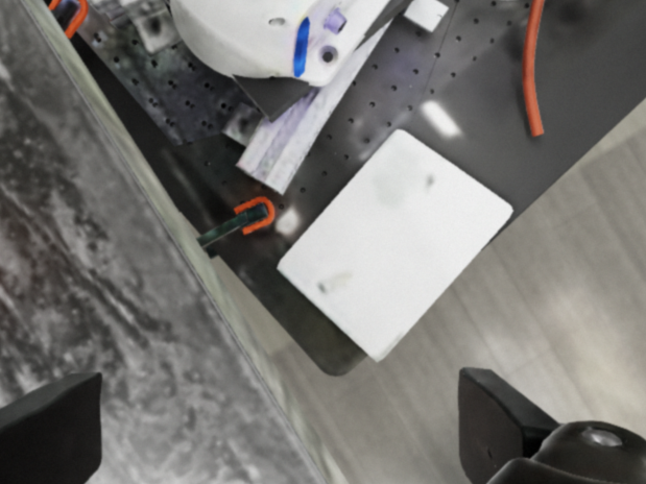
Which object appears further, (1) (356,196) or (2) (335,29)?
(1) (356,196)

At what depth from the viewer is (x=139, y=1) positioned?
42.5cm

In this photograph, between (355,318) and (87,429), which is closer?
(87,429)

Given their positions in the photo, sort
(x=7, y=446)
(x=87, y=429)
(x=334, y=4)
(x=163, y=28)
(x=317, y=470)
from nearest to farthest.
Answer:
(x=7, y=446), (x=87, y=429), (x=317, y=470), (x=334, y=4), (x=163, y=28)

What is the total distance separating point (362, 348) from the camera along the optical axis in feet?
1.58

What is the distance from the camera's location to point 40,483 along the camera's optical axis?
0.277 ft

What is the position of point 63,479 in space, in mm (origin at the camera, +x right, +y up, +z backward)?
(-49, -45, -92)

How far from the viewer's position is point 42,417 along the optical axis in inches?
3.35

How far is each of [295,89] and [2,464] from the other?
0.36 meters

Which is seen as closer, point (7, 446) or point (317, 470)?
point (7, 446)

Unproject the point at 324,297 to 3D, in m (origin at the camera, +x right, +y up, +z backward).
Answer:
(0.001, -0.056, -0.482)

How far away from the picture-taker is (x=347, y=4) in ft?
1.27

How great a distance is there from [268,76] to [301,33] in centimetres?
7.4

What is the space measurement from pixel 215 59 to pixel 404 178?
0.685 feet

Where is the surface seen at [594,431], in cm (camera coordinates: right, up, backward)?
(3.8, -2.6, -6.7)

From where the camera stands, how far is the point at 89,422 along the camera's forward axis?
10.4 cm

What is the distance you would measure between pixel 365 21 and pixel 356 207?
16.9 centimetres

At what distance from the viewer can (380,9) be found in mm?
395

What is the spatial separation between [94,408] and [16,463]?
28mm

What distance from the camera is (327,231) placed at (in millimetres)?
480

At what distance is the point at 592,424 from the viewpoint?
6.9cm

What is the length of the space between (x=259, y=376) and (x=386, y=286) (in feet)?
0.82

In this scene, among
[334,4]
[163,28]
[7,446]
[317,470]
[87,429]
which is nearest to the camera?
[7,446]
